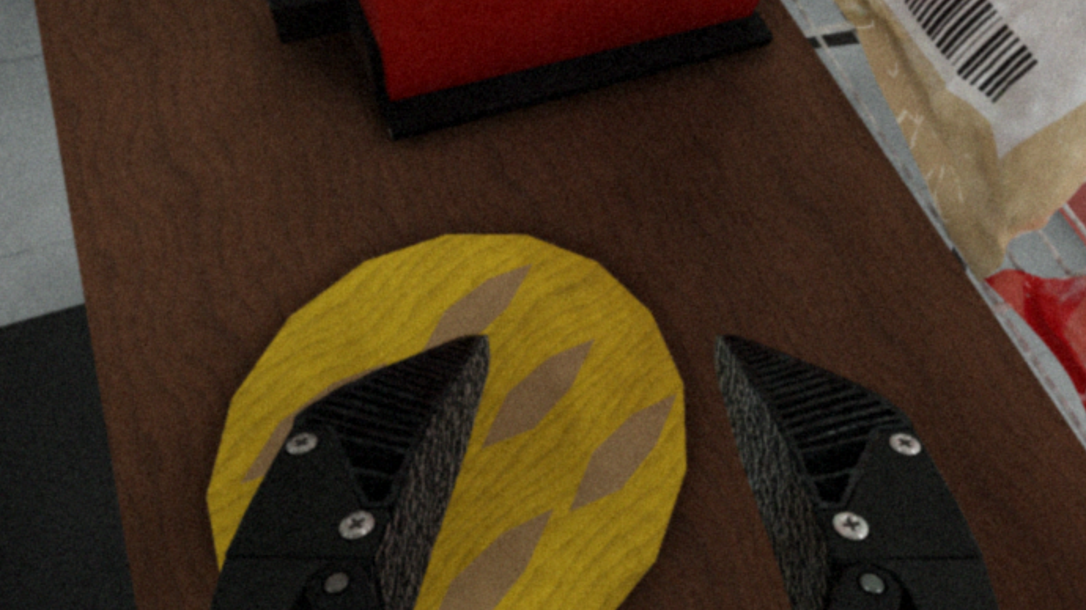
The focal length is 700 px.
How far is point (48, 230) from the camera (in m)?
1.121
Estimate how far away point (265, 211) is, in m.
0.241
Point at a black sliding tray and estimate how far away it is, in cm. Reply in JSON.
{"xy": [328, 2], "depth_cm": 25.3}
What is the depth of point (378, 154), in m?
0.259
